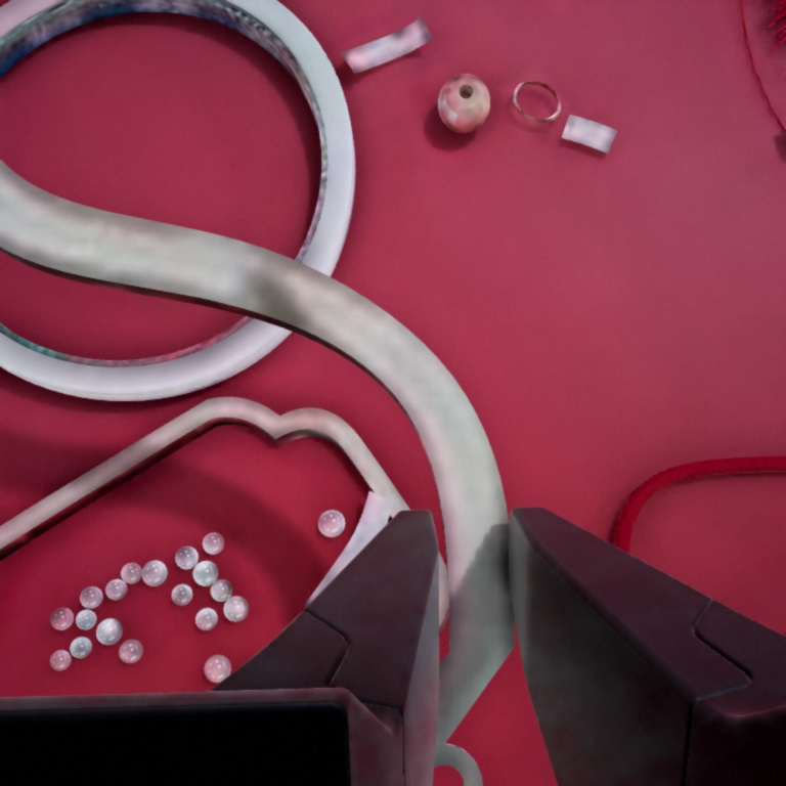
Question: Any idea how wide the bead near (471, 102) is?
Answer: I'd say 10 mm.

